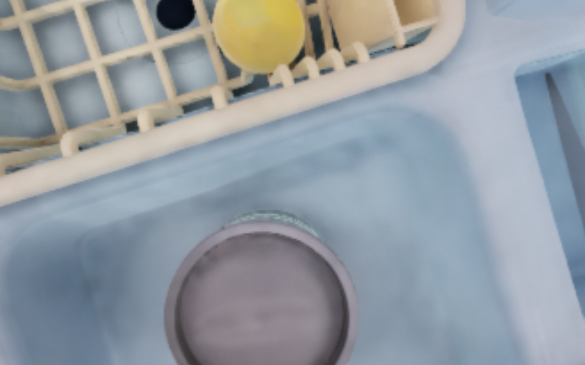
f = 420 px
1. How much farther from the camera is pixel (x=459, y=194) than pixel (x=379, y=66) (mm)?
24 mm
2. How much farther from the camera is pixel (x=373, y=317) than pixel (x=548, y=25)?
[1] 58 mm
[2] 32 mm
[3] 18 mm
1
3. How much farther from the camera is pixel (x=107, y=34) than pixel (x=550, y=6)?
[1] 96 mm
[2] 59 mm
2
